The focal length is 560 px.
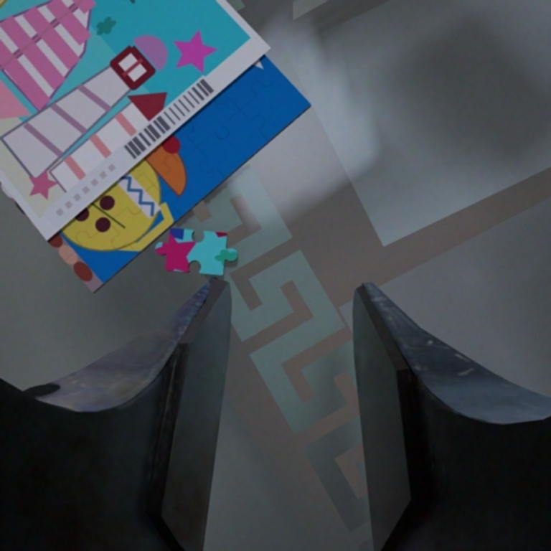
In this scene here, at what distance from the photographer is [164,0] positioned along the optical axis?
0.668 feet

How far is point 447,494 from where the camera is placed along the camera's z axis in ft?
0.236

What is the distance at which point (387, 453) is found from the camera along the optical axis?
0.100 m

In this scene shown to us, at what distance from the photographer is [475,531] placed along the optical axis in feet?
0.202

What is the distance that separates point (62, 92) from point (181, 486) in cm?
15.9

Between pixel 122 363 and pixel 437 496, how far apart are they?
0.052 meters

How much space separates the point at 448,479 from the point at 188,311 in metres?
0.065

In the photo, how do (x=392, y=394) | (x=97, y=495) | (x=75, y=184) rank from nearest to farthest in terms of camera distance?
(x=97, y=495) < (x=392, y=394) < (x=75, y=184)

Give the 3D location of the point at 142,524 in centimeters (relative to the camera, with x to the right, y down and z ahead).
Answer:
(-1.9, 3.6, 8.0)

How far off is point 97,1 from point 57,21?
0.053 feet

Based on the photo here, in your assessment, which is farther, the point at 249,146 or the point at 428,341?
the point at 249,146

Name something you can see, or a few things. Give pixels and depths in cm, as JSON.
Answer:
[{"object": "blue picture card", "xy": [169, 180], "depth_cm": 19.7}]

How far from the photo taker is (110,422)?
6.4cm

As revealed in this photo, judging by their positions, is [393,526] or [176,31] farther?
[176,31]

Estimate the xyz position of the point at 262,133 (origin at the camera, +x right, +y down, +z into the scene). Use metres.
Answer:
(-0.005, -0.050, 0.198)

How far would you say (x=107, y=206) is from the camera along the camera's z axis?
0.196 meters

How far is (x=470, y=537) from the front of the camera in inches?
2.50

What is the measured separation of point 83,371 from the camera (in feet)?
0.284
